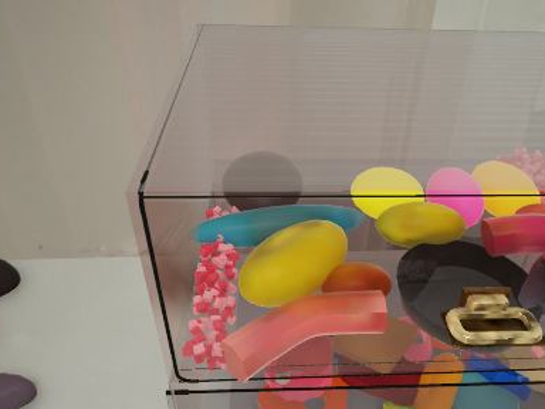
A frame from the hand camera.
<question>Tell me the distance between the camera and pixel (264, 389).</question>
<answer>26.8 cm</answer>
<question>Depth estimate for pixel (12, 288), please.</question>
<answer>49.4 cm</answer>
<question>What distance is there between pixel (26, 398) and pixel (251, 371)?</question>
<answer>24.2 cm</answer>
